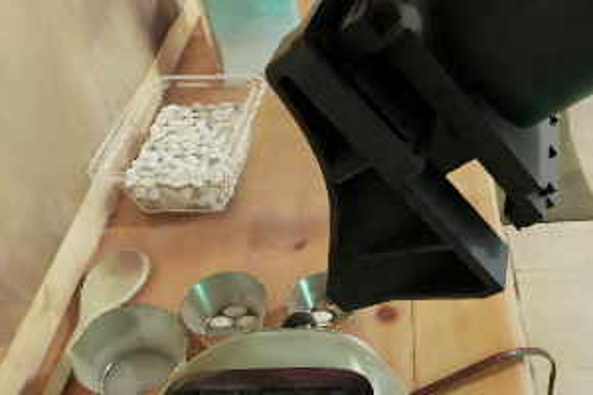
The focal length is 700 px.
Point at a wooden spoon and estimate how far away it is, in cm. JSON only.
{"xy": [97, 285], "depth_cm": 63.9}
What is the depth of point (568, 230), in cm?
190.2
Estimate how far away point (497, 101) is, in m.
0.204
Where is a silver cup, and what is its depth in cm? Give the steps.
Position in the image: (147, 346)
Endpoints: (94, 394), (164, 310)
Apparent size = √((164 − 94)² + (394 − 310)²) = 109 px
Physical size ≈ 8.2 cm
Distance = focal length × physical size / apparent size = 700 × 8.2 / 109 = 52.7 cm
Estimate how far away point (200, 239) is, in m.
0.680
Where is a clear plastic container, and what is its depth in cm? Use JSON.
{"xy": [188, 184], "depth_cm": 66.6}
